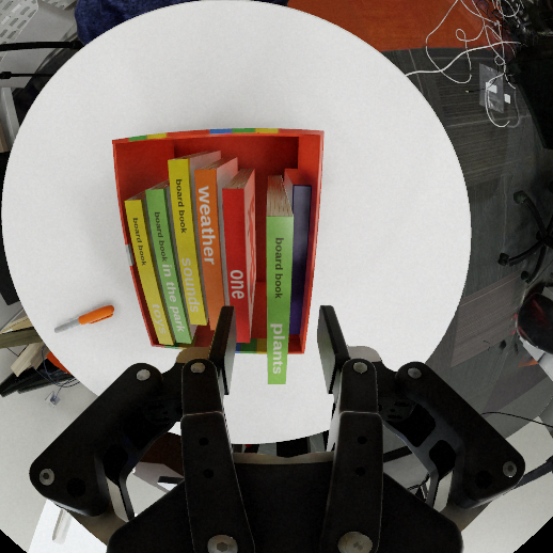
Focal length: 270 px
farther from viewpoint the small book at (279, 307) vs the point at (32, 180) = the point at (32, 180)
the point at (474, 336) depth estimate = 1361 mm
the point at (373, 376) or the point at (208, 199) farther away = the point at (208, 199)
the point at (210, 25) compared to the point at (34, 208), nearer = the point at (210, 25)
the point at (243, 56) distance to camera = 154 mm
